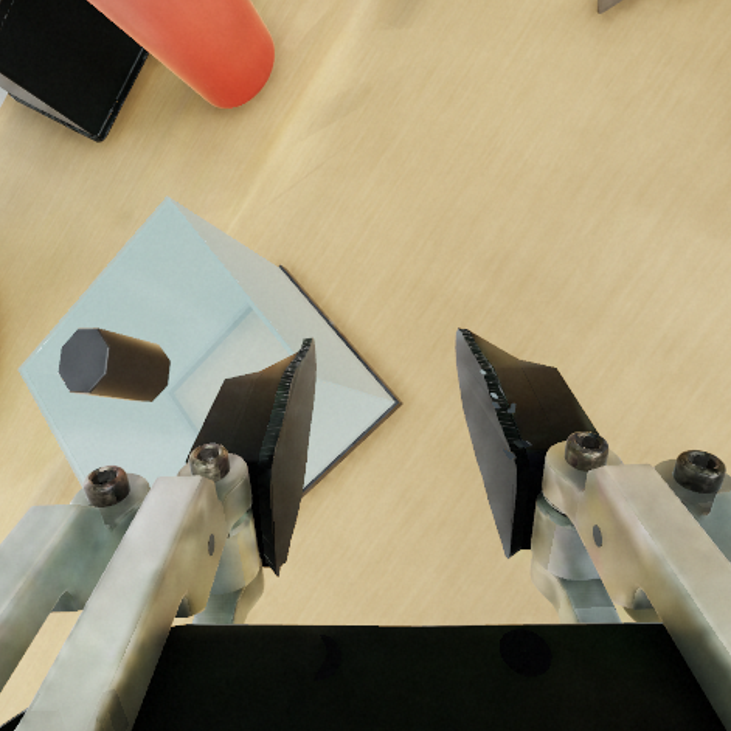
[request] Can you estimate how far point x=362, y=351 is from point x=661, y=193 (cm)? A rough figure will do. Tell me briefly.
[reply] Between point x=661, y=193 and point x=362, y=351, the distance is 15 centimetres.
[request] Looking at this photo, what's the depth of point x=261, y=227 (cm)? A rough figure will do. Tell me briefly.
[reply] Seen from the camera, point x=261, y=227 lies at a depth of 32 centimetres.
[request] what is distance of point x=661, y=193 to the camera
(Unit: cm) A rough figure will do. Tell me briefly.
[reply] The range from the camera to point x=661, y=193 is 24 centimetres.
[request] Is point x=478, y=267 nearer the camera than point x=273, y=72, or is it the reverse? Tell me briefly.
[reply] Of point x=478, y=267 and point x=273, y=72, nearest the camera position is point x=478, y=267.
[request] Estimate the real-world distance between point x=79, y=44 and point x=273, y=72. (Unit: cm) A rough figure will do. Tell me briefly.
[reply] The 3D distance between point x=79, y=44 and point x=273, y=72 comes to 12 centimetres.
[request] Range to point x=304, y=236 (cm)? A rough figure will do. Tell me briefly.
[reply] From the lens, point x=304, y=236 is about 31 centimetres away.
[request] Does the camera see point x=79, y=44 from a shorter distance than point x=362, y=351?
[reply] no
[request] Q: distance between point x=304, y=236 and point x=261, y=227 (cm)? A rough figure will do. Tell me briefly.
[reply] The Euclidean distance from point x=304, y=236 to point x=261, y=227 measures 3 centimetres.
